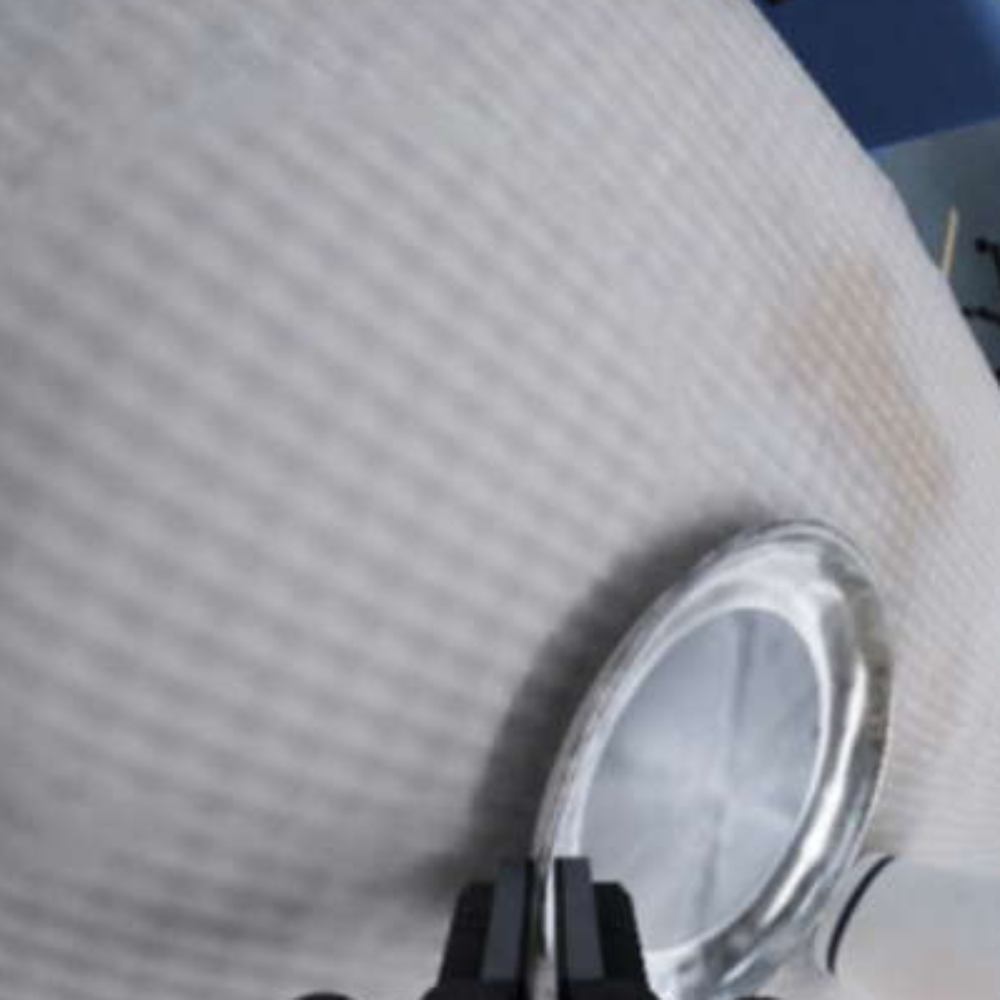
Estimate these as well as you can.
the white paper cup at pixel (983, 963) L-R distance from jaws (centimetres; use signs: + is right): 14
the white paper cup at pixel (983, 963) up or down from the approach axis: down
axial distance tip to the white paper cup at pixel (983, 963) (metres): 0.04
